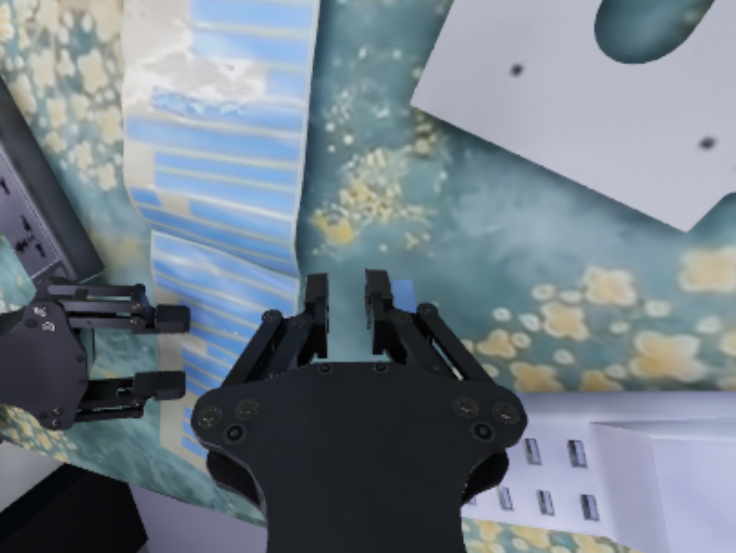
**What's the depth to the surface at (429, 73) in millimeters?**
155 millimeters

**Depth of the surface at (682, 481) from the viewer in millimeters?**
164 millimeters

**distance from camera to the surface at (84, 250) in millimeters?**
264 millimeters

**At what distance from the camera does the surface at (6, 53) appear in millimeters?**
241 millimeters

